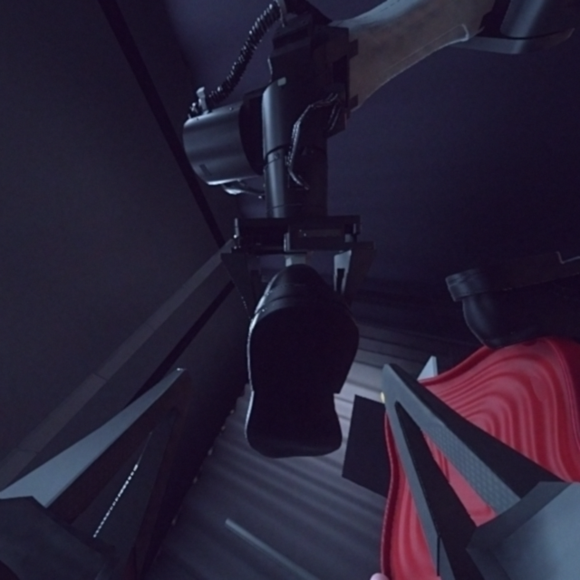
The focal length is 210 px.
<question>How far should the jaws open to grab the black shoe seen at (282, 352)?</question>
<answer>7.8 cm</answer>
